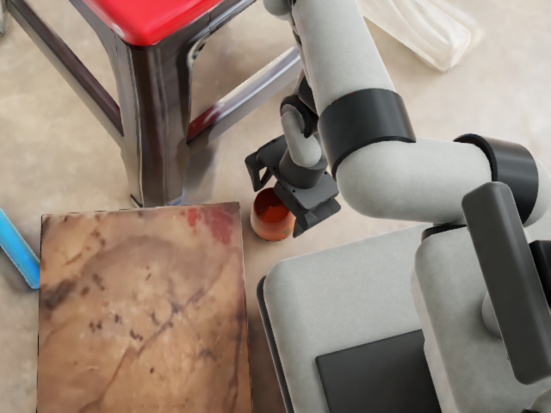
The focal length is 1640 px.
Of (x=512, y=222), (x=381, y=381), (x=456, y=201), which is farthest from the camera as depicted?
(x=381, y=381)

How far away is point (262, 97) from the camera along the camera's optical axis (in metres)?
2.166

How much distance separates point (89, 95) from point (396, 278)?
0.478 m

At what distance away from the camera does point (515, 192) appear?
1610 millimetres

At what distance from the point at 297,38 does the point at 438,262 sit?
1.304ft

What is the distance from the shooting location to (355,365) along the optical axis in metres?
1.959

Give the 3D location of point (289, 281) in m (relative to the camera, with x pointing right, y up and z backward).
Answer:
(0.017, -0.092, -2.002)

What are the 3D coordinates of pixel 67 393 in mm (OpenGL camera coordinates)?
(-266, -239, -2098)

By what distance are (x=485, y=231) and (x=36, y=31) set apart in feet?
3.059

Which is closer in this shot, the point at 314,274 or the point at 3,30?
the point at 314,274

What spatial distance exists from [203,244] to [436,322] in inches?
25.81

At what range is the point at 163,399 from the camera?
209.4 centimetres

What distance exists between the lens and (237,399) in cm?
209.2

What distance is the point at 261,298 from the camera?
2093mm

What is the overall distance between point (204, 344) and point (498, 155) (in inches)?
25.15

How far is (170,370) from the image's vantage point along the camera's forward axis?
6.910 feet

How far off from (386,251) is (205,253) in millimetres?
271

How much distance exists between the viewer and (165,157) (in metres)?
2.091

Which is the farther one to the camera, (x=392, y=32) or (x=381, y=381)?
(x=392, y=32)

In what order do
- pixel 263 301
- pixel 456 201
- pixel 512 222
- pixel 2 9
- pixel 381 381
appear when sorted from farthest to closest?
pixel 2 9 → pixel 263 301 → pixel 381 381 → pixel 456 201 → pixel 512 222

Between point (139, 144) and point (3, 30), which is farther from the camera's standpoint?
point (3, 30)

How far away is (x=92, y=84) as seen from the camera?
2144 millimetres

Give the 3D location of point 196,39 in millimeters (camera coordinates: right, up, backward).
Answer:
(-91, 193, -1896)
